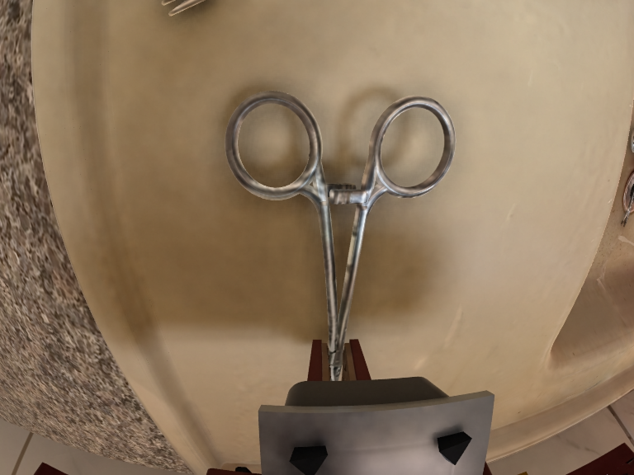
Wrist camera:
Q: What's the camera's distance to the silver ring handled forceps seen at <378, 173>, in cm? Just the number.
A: 8.1
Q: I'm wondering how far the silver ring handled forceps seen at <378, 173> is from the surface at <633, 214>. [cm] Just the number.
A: 42.3
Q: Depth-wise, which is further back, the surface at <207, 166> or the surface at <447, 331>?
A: surface at <447, 331>
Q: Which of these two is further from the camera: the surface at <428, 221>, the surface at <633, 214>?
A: surface at <633, 214>
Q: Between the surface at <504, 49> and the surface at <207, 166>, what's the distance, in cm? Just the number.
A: 12.1
